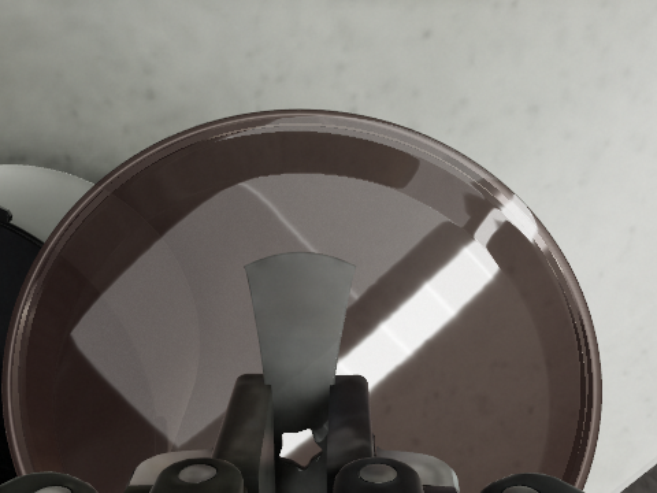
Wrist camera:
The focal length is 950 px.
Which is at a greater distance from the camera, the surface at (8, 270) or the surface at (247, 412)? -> The farther one is the surface at (8, 270).
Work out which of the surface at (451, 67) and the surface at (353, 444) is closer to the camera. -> Looks like the surface at (353, 444).
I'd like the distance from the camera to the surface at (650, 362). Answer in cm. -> Roughly 29.7 cm from the viewpoint.
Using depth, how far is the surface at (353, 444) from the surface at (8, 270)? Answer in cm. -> The distance is about 18.7 cm.
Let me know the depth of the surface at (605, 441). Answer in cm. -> Around 30.3 cm.
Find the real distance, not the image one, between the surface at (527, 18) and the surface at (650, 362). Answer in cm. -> Close to 11.3 cm.
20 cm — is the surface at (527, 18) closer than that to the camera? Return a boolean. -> False
